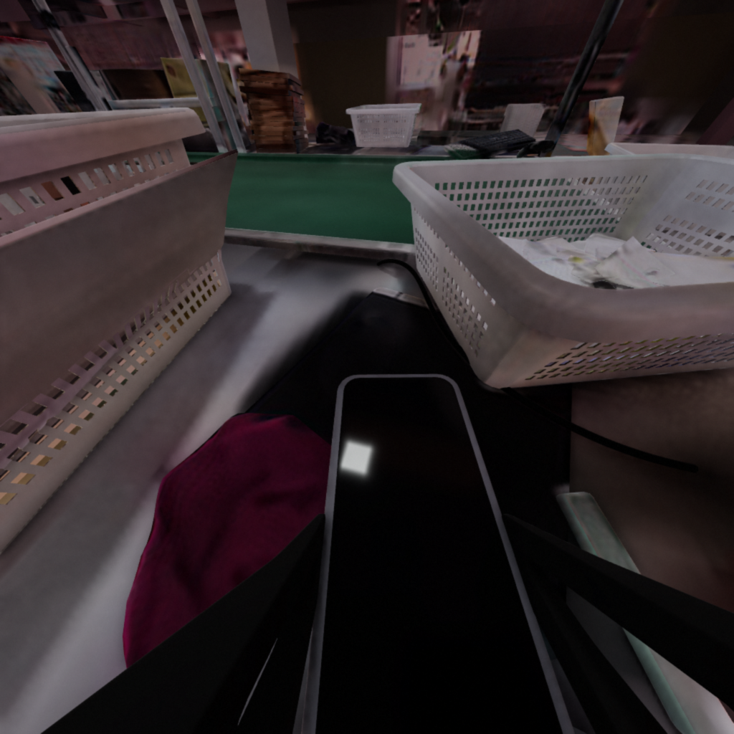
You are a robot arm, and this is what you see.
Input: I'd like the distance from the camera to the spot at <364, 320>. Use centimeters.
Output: 24.5 cm.
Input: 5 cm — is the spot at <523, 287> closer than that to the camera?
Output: No.
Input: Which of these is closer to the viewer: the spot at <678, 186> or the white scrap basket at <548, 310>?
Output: The white scrap basket at <548, 310>.
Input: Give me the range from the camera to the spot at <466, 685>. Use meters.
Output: 0.065 m.
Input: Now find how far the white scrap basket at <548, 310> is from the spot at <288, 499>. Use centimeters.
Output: 16.0 cm.
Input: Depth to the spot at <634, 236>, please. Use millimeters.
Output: 319 mm.
